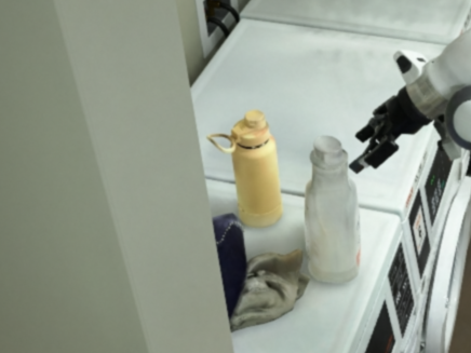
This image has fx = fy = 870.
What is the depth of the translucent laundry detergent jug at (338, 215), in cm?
164.5
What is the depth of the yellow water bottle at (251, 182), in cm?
178.0
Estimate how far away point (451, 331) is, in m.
2.589
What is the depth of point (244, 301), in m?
1.628
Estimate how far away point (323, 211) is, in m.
1.583
